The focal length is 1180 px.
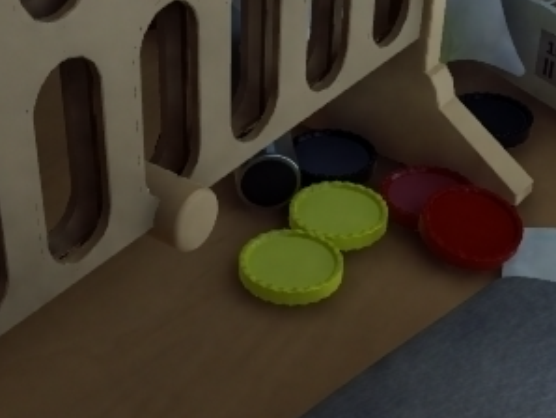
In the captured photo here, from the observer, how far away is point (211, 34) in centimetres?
29.6

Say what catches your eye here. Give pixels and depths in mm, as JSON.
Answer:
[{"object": "yellow disc", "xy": [351, 202], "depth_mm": 396}]

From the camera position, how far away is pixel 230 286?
0.365 metres

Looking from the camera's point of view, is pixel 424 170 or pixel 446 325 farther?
pixel 424 170

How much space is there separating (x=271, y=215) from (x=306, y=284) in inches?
1.72

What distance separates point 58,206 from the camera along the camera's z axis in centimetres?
39.8

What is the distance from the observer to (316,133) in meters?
0.428

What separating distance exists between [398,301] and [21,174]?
0.476 ft

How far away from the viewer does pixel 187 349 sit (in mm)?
341

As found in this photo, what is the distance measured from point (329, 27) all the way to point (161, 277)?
0.092 m

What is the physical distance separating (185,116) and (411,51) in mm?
108

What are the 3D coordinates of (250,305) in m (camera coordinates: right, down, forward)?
(-0.008, 0.029, 0.358)

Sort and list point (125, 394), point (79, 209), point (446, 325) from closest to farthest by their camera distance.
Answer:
1. point (446, 325)
2. point (79, 209)
3. point (125, 394)

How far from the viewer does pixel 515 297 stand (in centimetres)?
24.9

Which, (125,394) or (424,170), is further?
(424,170)

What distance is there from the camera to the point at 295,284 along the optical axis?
1.179 feet

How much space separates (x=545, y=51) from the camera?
1.460ft

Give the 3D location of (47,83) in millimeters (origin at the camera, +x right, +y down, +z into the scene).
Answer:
(-91, -50, 467)
